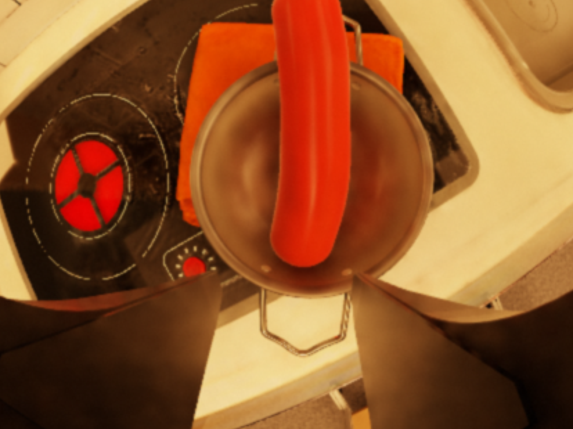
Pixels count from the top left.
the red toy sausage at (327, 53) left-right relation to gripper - right
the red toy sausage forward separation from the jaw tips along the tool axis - 4.4 cm
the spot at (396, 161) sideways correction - right 4.7 cm
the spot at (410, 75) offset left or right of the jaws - right 6.1 cm
